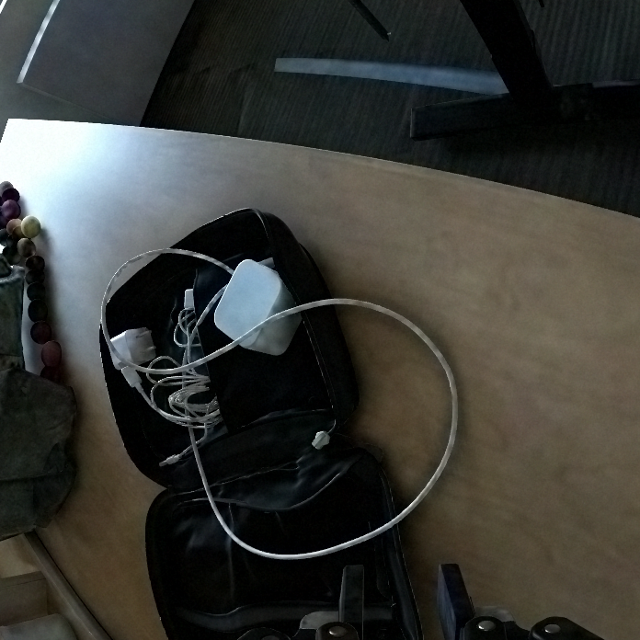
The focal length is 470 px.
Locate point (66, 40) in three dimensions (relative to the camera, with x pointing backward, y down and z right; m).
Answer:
(-1.291, -0.936, -0.916)

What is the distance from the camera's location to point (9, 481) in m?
0.457

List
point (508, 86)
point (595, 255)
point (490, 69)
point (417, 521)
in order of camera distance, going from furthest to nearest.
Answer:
point (490, 69) > point (508, 86) > point (417, 521) > point (595, 255)

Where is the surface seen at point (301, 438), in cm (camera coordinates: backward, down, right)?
(-27.6, 7.0, -1.2)

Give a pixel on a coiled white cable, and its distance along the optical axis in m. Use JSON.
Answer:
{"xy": [211, 406], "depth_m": 0.314}

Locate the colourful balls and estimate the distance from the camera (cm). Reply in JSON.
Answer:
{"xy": [3, 226], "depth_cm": 61.8}

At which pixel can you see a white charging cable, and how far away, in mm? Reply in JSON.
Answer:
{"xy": [130, 370], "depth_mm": 351}

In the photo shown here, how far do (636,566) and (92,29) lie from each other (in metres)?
1.908

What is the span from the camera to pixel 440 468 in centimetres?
22.9

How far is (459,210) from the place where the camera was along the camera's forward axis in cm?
24.0

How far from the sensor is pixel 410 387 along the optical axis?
9.90 inches

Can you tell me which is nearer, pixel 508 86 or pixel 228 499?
pixel 228 499

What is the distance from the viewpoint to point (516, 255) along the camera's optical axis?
22.2cm

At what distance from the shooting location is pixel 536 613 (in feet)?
0.657

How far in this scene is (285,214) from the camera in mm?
309

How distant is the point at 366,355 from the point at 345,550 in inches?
4.43

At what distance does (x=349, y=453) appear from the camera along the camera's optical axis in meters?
0.260

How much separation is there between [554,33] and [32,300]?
3.826 ft

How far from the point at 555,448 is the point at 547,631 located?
0.388 feet

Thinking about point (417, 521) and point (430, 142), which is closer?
point (417, 521)
